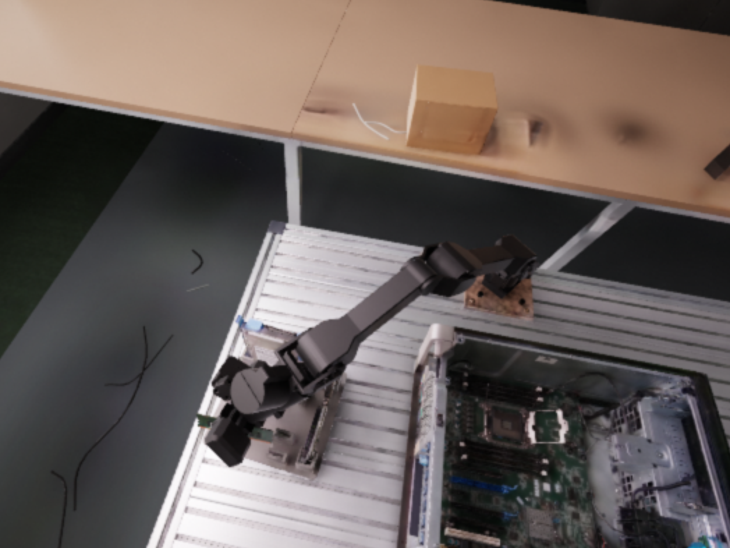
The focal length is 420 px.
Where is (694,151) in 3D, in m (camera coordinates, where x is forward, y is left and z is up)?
(1.523, -1.118, 0.415)

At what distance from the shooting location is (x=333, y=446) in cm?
77.4

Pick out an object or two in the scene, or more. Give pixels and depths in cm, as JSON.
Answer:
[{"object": "carton", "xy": [443, 108], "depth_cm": 128.2}]

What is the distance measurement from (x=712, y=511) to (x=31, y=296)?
229.8cm

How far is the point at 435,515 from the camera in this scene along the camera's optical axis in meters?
0.571

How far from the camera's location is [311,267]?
1.003 meters

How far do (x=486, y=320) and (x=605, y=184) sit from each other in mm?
740

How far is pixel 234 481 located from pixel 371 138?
1.093 m

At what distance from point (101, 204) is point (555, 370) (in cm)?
223.2

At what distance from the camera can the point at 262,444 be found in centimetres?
75.6

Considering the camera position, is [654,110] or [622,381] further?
[654,110]

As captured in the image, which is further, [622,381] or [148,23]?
[148,23]

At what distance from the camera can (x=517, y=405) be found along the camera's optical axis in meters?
0.830

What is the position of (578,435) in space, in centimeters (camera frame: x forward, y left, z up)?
(80.7, -39.7, -30.3)

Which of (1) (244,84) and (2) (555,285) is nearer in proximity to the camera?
(2) (555,285)

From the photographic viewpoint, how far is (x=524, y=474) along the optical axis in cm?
75.7

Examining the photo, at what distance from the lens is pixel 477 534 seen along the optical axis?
0.683 m

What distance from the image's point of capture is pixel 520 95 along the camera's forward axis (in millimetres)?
1634
